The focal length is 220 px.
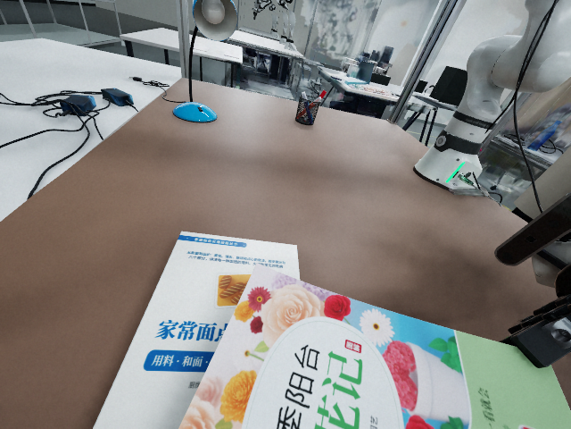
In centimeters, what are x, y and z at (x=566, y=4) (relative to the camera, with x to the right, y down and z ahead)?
(58.6, -43.7, 46.3)

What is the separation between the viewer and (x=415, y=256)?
45.1cm

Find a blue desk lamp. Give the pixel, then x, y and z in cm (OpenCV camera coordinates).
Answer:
[213,14], at (-17.3, -48.1, 53.4)

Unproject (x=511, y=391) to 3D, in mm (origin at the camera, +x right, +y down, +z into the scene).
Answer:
(159, 124, 156)

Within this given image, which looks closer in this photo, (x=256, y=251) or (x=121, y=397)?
(x=121, y=397)

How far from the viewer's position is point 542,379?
0.159 m

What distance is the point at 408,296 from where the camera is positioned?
37.0 centimetres

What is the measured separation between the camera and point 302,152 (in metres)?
0.718

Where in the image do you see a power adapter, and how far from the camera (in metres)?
(77, 100), 0.612 metres

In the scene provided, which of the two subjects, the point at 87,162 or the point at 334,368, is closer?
the point at 334,368

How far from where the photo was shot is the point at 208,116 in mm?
737

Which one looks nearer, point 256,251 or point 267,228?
point 256,251

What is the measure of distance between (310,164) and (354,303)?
0.514 m

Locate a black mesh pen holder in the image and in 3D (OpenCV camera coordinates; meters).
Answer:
[308,121], at (0.099, -0.403, 0.968)

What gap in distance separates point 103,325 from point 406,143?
1204 mm

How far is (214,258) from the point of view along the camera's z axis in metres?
0.291

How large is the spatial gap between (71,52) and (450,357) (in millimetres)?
1691

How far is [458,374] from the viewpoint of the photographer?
0.537 ft

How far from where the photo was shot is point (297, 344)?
0.576ft

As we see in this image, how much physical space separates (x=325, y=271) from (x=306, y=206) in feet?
0.569
